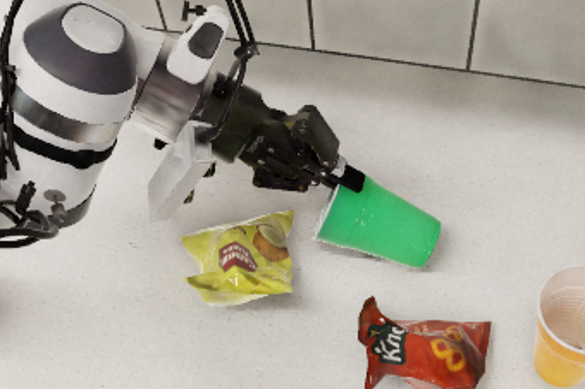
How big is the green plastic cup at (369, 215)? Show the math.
Actual span: about 12.4 cm
Edges: (325, 203), (438, 234)
Span in the image = sqrt((438 - 325)^2 + (234 - 203)^2) = 117 px
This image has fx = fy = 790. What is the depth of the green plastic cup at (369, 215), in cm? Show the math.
Distance from the camera = focal length * actual span / span in the image = 790 * 12.4 / 117 = 83.7 cm
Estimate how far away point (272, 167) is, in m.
0.773
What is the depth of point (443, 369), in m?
0.746
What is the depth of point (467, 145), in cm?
94.8
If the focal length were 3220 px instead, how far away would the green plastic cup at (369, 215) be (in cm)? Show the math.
Distance from the camera = focal length * actual span / span in the image = 3220 * 12.4 / 117 = 341.3 cm
